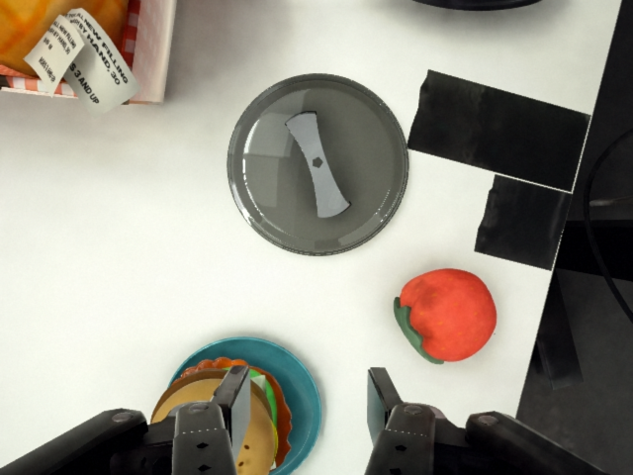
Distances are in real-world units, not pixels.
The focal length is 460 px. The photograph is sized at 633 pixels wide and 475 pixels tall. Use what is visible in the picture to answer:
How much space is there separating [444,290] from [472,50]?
0.499ft

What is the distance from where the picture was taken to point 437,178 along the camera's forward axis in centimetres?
28.5

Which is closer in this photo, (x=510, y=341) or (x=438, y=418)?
(x=438, y=418)

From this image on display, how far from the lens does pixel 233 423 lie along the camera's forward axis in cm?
13.5

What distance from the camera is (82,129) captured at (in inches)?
11.14

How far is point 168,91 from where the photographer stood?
283mm

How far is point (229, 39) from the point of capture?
0.282 m

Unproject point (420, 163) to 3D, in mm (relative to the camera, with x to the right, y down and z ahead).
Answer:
(65, -46, 285)

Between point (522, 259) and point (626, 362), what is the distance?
1015mm

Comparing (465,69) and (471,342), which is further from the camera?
(465,69)

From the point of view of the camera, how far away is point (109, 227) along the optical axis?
28.5 centimetres

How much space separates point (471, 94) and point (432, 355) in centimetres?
16.1

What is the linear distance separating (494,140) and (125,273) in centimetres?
24.5

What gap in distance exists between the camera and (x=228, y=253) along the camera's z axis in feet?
0.936

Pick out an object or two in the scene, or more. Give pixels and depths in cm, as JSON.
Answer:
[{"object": "round red toy", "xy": [434, 305], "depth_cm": 24.2}]

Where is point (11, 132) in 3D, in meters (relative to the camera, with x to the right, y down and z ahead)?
(-0.189, -0.065, 0.283)

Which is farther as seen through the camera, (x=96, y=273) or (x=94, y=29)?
(x=96, y=273)

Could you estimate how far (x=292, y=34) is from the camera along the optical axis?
0.282 m
